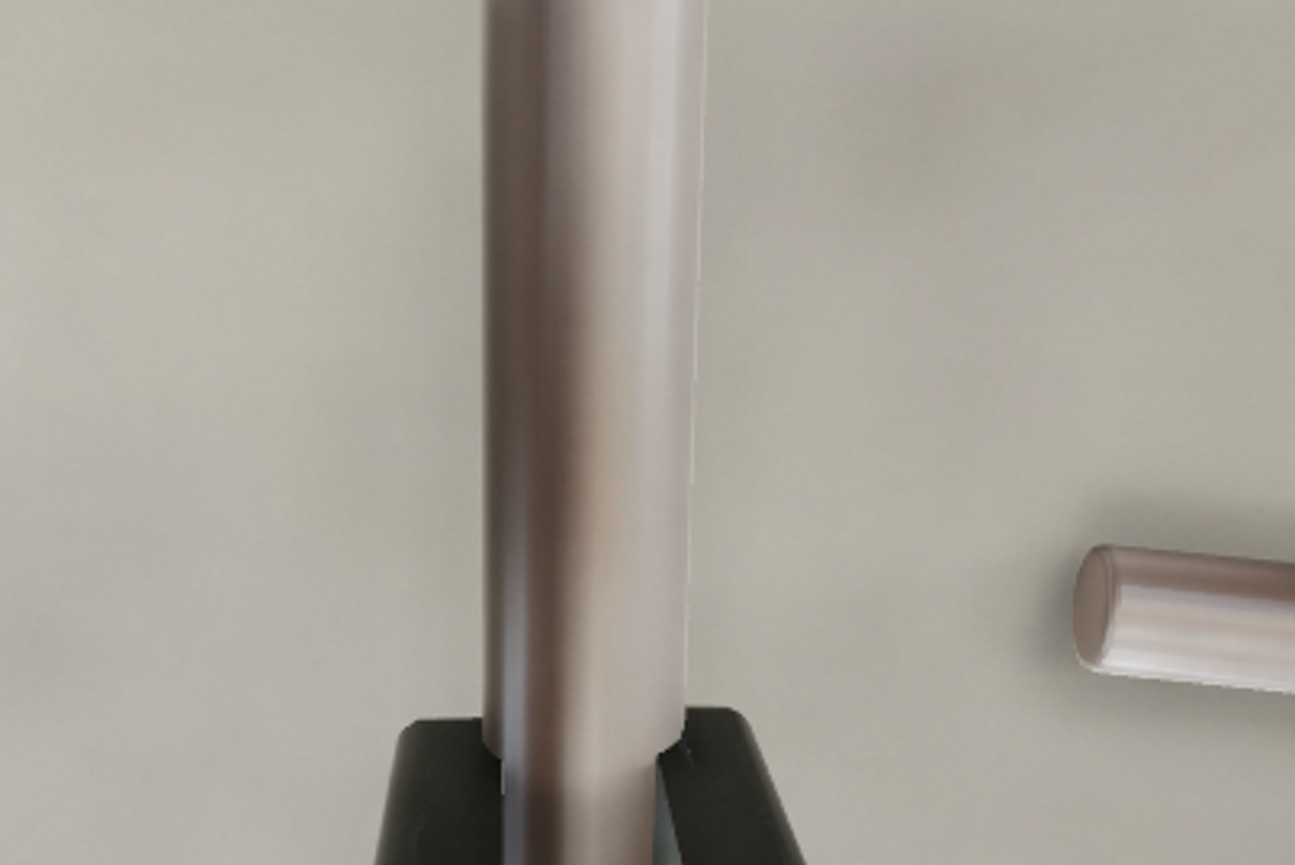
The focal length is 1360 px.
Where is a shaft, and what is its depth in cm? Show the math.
Position in the image: (1126, 586)
Opposite edges: (1199, 681), (1211, 553)
Size in the image = √((1211 - 1199)² + (681 - 553)²) = 129 px
True size ≈ 1.2 cm
Depth = focal length · true size / size in the image = 1360 · 1.2 / 129 = 12.7 cm
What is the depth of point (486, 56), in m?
0.071
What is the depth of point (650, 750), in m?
0.077
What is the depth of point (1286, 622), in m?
0.121
